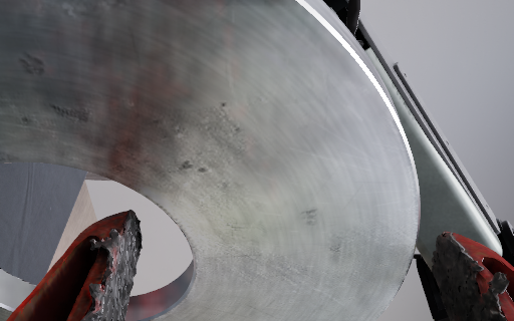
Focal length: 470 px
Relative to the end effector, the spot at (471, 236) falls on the right.
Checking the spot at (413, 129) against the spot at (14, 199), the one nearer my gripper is the spot at (14, 199).
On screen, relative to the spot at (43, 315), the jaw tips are higher.
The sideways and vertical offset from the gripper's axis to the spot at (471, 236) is 21 cm to the right and 23 cm down.
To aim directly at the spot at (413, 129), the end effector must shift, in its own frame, down.
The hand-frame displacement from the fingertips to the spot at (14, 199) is 20 cm to the left, 13 cm down and 23 cm forward.
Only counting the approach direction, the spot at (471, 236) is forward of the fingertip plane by 32 cm.
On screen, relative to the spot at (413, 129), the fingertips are lower.
